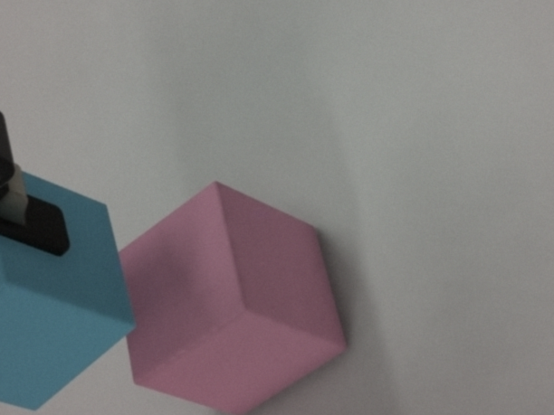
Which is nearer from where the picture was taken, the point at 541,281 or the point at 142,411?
the point at 541,281

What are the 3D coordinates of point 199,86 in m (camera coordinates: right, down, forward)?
(-0.037, -0.058, 0.695)

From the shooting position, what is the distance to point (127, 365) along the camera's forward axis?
0.667 metres

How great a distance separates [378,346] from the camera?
1.870 ft

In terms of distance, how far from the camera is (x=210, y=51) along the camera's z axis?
0.698m

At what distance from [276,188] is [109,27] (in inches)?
6.84

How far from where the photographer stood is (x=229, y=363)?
568 mm

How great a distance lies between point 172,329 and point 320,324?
58mm

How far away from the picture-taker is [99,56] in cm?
75.8

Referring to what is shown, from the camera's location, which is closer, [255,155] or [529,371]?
[529,371]

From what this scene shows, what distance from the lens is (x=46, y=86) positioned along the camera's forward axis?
2.566 feet

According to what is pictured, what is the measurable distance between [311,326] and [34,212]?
11.7 cm

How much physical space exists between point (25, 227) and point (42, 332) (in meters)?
0.039

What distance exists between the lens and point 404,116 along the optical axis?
1.966ft

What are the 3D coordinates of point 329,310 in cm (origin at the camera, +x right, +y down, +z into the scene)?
(2.1, 4.1, 58.5)

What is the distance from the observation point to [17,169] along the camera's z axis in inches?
20.12

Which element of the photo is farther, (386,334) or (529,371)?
(386,334)
